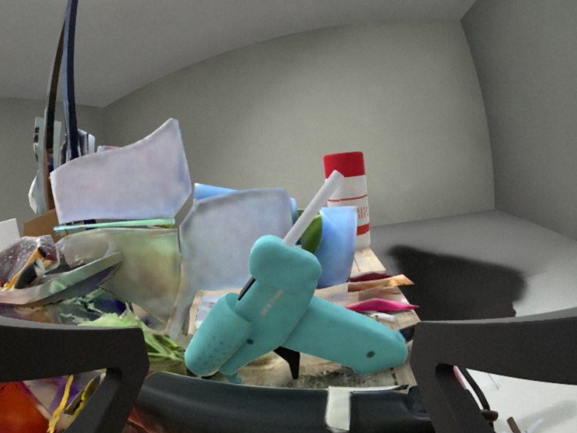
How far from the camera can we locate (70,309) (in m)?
0.157

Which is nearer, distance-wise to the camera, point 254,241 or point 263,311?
point 263,311

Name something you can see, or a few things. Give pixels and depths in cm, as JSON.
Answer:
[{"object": "bright pink ribbon", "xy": [364, 305], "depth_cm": 25.4}, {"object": "pale curved sheets", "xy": [163, 179], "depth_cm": 25.5}, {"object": "teal glue gun", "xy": [288, 304], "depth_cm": 15.2}]

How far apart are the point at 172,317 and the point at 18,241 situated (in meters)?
0.234

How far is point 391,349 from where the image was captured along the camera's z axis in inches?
6.39

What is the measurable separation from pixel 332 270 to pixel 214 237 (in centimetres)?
12.4

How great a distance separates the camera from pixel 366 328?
0.162m

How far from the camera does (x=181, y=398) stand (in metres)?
0.107

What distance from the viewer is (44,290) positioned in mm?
130

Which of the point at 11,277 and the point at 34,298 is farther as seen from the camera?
the point at 11,277

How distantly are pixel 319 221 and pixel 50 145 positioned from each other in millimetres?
418

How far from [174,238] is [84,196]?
0.141 metres

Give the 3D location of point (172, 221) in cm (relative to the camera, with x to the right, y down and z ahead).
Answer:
(-11.8, 0.5, 24.7)

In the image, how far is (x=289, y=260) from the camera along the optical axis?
14.5 centimetres

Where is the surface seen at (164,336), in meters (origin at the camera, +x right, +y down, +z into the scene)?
(-0.107, 0.103, 0.191)

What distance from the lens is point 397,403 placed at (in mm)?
94

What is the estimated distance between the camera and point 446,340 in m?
0.047
